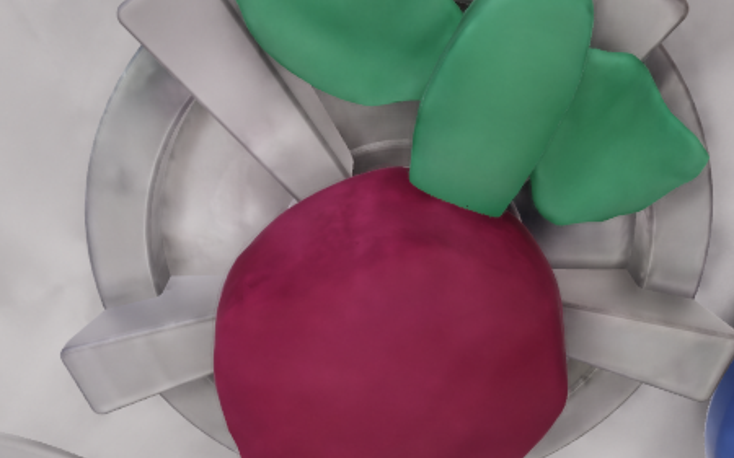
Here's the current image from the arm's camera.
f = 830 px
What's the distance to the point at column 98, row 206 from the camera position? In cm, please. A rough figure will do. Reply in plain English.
From the lens, the point at column 98, row 206 is about 17 cm away.
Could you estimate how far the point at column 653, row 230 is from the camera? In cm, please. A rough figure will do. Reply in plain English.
Measured from the camera, the point at column 653, row 230 is 17 cm away.
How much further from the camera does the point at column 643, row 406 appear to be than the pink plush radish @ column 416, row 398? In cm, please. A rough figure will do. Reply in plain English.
From the camera, the point at column 643, row 406 is more distant than the pink plush radish @ column 416, row 398 by 7 cm.
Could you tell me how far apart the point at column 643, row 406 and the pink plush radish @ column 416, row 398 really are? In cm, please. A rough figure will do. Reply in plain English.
The estimated distance from the pink plush radish @ column 416, row 398 to the point at column 643, row 406 is 10 cm.
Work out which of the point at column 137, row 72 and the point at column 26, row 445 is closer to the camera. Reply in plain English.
Between the point at column 137, row 72 and the point at column 26, row 445, the one that comes first in depth is the point at column 137, row 72.
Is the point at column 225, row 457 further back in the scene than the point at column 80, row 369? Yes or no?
Yes.
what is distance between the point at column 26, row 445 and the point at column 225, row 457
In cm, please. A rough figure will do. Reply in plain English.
Going straight from the point at column 26, row 445 to the point at column 225, row 457 covers 5 cm.
